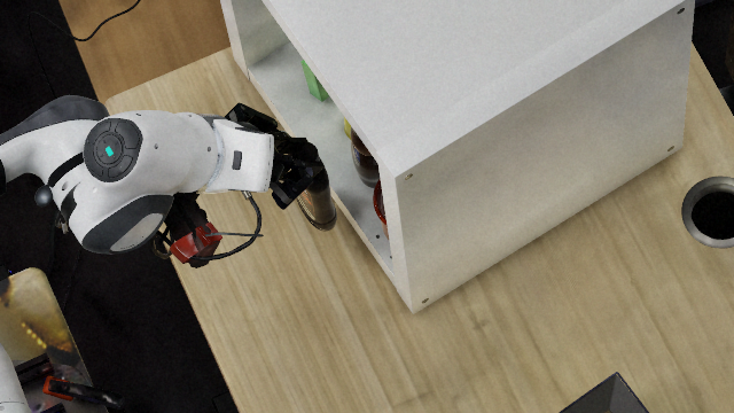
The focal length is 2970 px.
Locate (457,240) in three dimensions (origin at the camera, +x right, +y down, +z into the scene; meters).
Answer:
(0.104, 0.039, 3.426)

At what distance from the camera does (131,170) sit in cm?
310.8

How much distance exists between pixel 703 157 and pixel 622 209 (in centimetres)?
12.0

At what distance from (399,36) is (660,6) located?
285 millimetres

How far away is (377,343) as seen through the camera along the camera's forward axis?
353.4cm

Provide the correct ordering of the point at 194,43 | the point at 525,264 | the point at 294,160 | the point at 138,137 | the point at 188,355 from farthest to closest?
the point at 188,355
the point at 194,43
the point at 525,264
the point at 294,160
the point at 138,137

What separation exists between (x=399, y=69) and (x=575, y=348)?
0.486m

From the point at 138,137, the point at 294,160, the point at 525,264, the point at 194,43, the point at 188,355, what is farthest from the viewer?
the point at 188,355

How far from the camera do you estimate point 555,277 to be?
3555 mm

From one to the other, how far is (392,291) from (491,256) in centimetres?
12.7

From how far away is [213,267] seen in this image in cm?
358.4

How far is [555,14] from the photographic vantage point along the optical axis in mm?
3232

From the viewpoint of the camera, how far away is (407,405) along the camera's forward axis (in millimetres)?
3502

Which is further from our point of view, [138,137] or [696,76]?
[696,76]

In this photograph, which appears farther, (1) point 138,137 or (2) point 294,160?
(2) point 294,160

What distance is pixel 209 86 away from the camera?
12.071ft

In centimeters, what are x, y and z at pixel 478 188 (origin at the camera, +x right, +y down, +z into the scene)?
(12.5, -2.0, 333.3)

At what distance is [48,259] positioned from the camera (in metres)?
4.716

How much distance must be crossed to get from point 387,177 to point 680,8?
1.220ft

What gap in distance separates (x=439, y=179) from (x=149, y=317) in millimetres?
1500

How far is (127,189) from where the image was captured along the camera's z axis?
10.280 feet

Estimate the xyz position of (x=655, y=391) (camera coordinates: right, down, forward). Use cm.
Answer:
(33.9, 21.8, 349.2)

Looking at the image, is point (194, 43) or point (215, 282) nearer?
point (215, 282)
